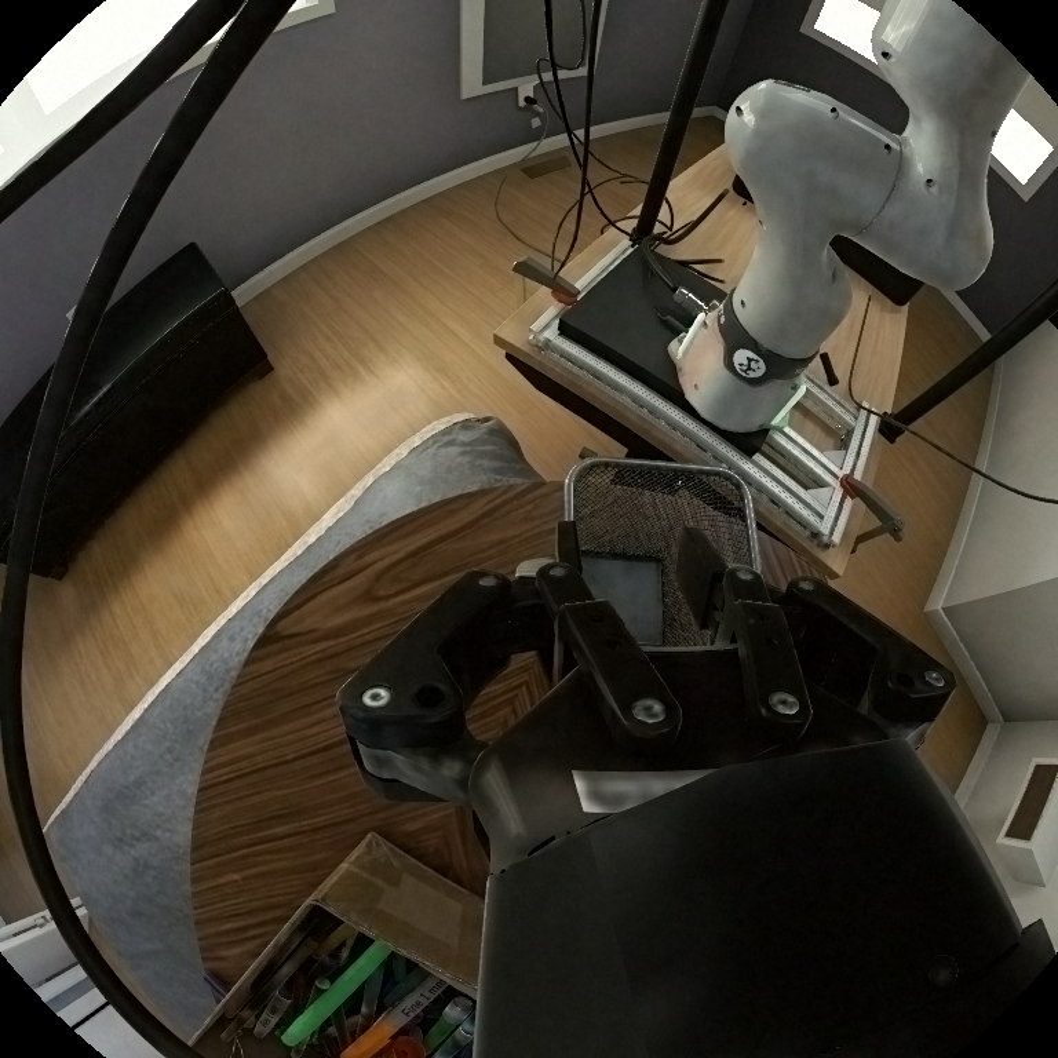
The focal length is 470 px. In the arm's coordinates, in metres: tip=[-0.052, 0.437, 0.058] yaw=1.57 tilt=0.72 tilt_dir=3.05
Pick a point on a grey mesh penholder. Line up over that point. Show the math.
Grey mesh penholder: pixel (628, 595)
Going straight down, the gripper lands at: (569, 605)
Error right in the image: about 0.041 m
Error up in the image: about 0.008 m
Image right, in the arm's axes = (cos(yaw), sin(yaw)) = (cos(1.57), sin(1.57)) = (0.001, 1.000)
Image up, in the arm's axes = (-sin(yaw), cos(yaw)) = (-1.000, 0.001)
Move = error right * image right + error up * image up = 0.041 * (0.001, 1.000) + 0.008 * (-1.000, 0.001) = (-0.008, 0.041) m
Target = tip + move = (-0.052, 0.437) + (-0.008, 0.041) = (-0.060, 0.478) m
Distance to move = sqrt((-0.008)^2 + 0.041^2) = 0.042 m
Lined up before the move (within 0.02 m)? 0.042 >= 0.02, so no
